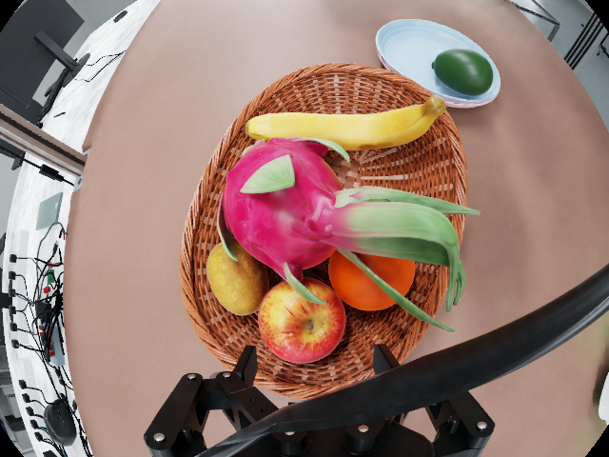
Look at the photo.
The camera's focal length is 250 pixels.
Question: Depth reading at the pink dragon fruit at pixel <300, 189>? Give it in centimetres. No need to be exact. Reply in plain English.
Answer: It's 16 cm away.

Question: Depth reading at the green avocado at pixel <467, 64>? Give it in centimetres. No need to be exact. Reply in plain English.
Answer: It's 21 cm away.

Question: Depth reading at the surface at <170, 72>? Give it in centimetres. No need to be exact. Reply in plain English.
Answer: It's 40 cm away.

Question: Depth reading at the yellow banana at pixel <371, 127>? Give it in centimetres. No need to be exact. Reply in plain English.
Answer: It's 23 cm away.

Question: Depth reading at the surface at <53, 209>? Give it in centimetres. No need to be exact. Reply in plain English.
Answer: It's 38 cm away.

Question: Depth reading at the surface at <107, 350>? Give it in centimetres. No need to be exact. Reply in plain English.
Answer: It's 28 cm away.

